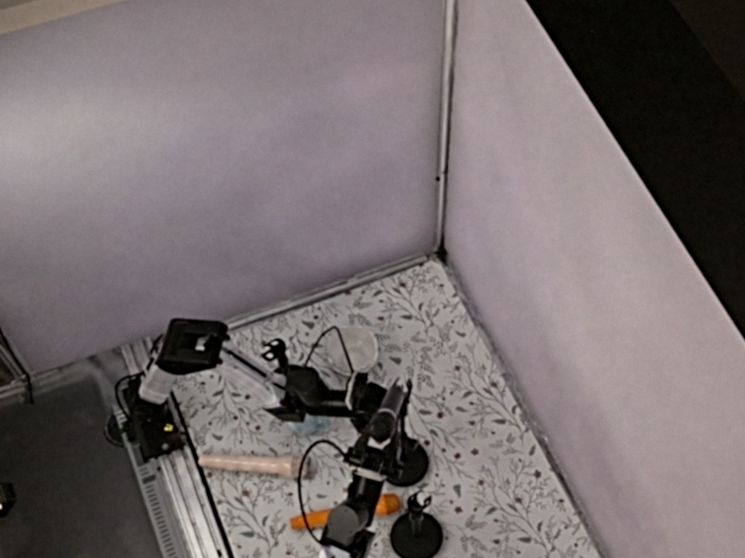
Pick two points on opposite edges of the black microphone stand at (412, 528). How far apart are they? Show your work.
Real size ~ 10.7 cm
Endpoints: (389, 536), (437, 521)
Apparent size = sqrt((437 - 389)**2 + (536 - 521)**2) = 50 px
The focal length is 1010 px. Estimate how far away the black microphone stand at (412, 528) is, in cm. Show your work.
Depth = focal length * real size / apparent size = 1010 * 10.7 / 50 = 216.1 cm
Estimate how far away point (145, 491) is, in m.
2.19
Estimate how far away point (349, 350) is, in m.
2.35
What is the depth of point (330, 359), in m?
2.27
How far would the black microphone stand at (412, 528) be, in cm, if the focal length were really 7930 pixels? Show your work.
Depth = focal length * real size / apparent size = 7930 * 10.7 / 50 = 1697.0 cm
